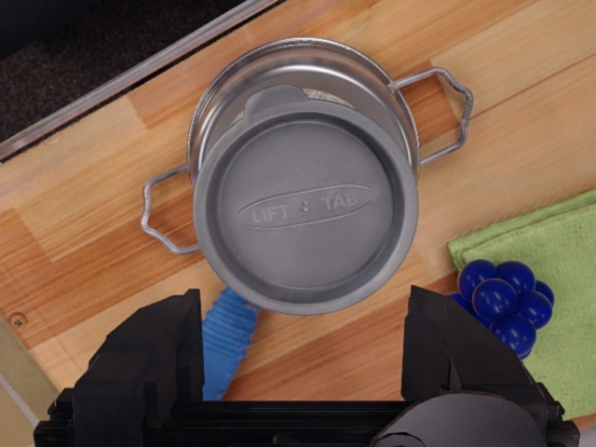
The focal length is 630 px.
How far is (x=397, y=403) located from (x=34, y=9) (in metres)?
0.540

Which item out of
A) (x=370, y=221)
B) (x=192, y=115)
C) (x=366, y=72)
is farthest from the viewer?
(x=192, y=115)

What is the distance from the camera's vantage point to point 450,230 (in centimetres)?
27.5

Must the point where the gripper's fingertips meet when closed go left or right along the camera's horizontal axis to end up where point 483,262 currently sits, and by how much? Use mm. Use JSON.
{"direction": "right", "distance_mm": 75}

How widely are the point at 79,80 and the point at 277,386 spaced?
1.948ft

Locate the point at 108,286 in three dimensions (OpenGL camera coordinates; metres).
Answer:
(-0.085, -0.028, -0.281)

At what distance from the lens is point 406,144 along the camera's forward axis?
234 millimetres

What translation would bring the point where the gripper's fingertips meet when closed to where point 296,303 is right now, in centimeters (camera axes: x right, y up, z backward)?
(-0.2, 0.4, -3.1)

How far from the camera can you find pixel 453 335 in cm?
12.9

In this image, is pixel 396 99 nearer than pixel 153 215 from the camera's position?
Yes

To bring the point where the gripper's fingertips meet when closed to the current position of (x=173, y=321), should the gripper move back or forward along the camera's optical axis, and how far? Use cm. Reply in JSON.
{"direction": "back", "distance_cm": 2.4}

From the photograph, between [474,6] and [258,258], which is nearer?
[258,258]

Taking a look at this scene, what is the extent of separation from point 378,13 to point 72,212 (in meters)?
0.153

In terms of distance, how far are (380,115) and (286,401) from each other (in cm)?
13.5

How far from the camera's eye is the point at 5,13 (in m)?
0.506

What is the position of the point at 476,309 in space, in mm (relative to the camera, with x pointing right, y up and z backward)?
(71, -34, -251)

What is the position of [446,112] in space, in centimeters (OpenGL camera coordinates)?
(6.2, 4.6, -26.0)

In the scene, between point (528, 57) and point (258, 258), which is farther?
point (528, 57)

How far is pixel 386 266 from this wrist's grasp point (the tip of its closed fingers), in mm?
39

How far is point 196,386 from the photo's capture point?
13.7 cm

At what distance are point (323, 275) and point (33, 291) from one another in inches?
6.09

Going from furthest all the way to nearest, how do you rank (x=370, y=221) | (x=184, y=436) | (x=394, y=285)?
(x=394, y=285)
(x=370, y=221)
(x=184, y=436)

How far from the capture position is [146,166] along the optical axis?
0.870 feet

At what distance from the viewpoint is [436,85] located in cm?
25.7

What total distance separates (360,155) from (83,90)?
669mm

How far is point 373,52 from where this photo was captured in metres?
0.252

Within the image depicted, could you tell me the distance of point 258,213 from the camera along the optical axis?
18.8 centimetres
